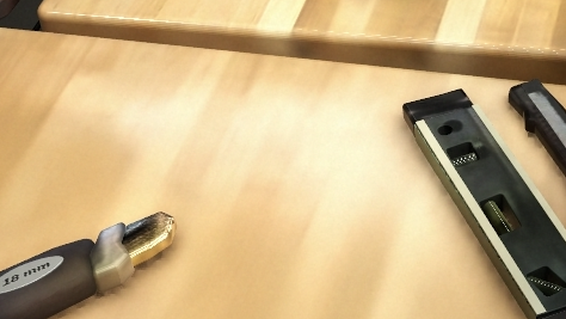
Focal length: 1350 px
(1) Are the camera and the black spirit level @ (543, 245) separated by more than 41 centimetres? Yes or no?
Solution: Yes.
(2) Is the distance from the camera to pixel (93, 197) smaller than the distance from the camera to pixel (493, 317)? Yes or no?
Solution: No.
(3) For this photo, is pixel (405, 241) or pixel (514, 65) closer to the camera?
Solution: Pixel (405, 241).
(4) If I drew a straight line from pixel (405, 241) to the black spirit level @ (543, 245), how long would it be (centimeters)? Roughly is fine. Don't use digits.
Solution: Eight centimetres.
(5) Give the 3D distance separating pixel (514, 65) and pixel (496, 91). In centimeters, please. Roughly is fine. Don't use digits.
Solution: Five centimetres.
(6) Calculate the distance from pixel (93, 197) to pixel (198, 203). In centimeters, please. Roughly is fine. Don't use digits.
Solution: Seven centimetres.
(7) How far away from the viewer does pixel (496, 91) sit (centimeters)? Roughly is fine. Don't use digits.
Solution: Eighty-nine centimetres.
